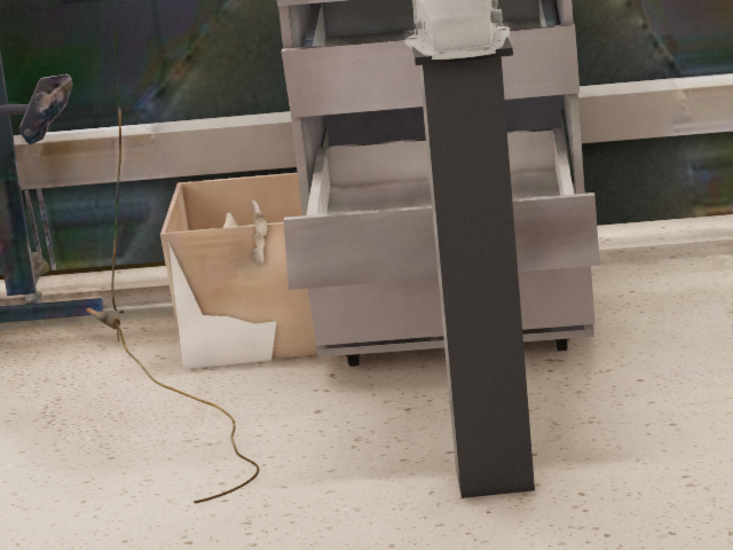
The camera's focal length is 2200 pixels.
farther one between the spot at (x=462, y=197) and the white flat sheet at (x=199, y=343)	The white flat sheet at (x=199, y=343)
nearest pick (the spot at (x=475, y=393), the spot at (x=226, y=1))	The spot at (x=475, y=393)
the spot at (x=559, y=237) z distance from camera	14.0 feet
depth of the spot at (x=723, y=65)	17.2 feet
